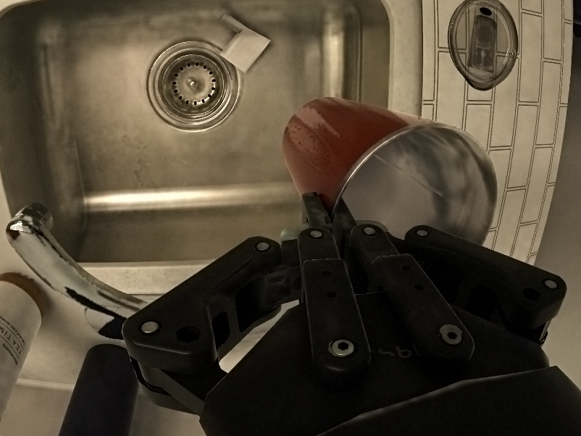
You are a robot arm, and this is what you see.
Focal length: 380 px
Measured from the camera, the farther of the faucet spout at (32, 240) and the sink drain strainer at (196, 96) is the sink drain strainer.
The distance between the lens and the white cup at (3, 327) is 286 millimetres.
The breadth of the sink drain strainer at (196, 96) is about 79 millimetres.
